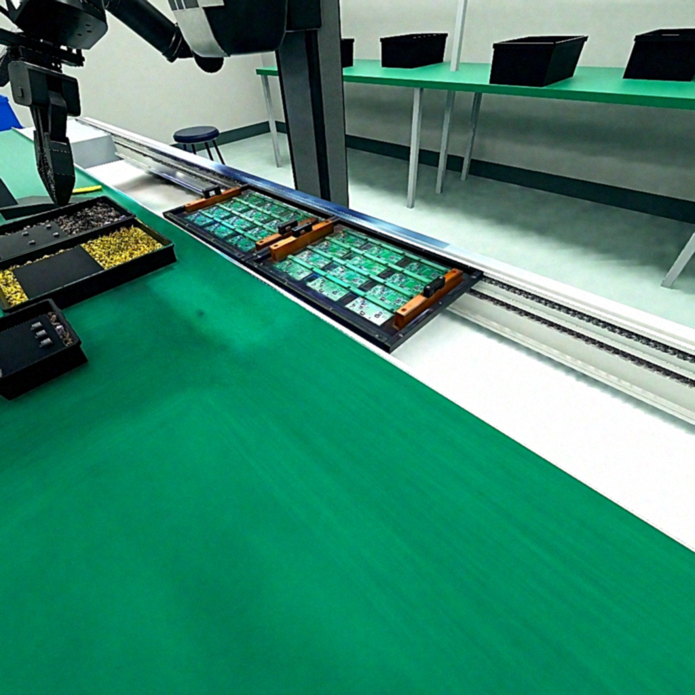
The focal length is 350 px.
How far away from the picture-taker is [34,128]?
1622mm

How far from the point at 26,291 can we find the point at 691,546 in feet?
2.719

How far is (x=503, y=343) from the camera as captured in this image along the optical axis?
590mm

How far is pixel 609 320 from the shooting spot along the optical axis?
45.6cm

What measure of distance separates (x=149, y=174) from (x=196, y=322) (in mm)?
1199

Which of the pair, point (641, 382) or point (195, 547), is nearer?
point (195, 547)

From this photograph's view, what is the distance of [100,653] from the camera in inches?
9.41

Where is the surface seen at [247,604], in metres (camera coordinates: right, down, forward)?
(-0.072, 0.185, 0.255)

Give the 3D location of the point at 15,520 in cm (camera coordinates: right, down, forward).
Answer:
(-28.8, 15.0, 30.7)

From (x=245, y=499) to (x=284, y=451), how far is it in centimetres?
5.4

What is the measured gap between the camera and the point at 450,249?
0.621 meters

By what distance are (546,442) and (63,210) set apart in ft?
3.270

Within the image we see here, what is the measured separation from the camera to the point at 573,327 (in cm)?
49.6

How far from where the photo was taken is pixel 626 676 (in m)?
0.218

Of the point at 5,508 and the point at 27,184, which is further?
the point at 27,184

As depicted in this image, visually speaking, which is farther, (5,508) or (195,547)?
(5,508)

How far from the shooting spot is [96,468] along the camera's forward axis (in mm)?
340
